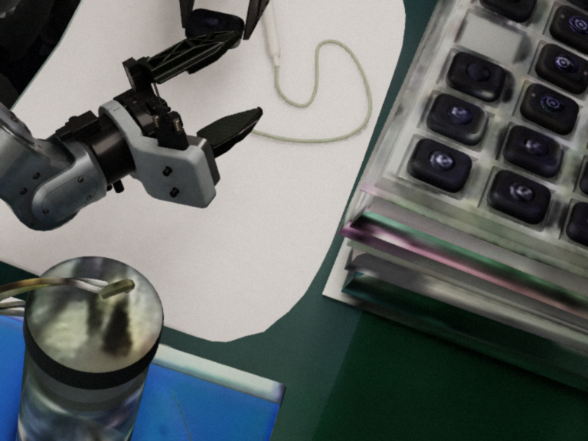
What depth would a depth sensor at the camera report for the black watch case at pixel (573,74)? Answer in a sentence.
It's about 124 cm away.

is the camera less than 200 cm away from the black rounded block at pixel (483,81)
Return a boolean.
true

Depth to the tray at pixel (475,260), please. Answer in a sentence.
It's roughly 113 cm from the lens.

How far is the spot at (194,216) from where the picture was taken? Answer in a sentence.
The depth is 121 cm.

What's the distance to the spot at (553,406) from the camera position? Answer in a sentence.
That's 117 cm.

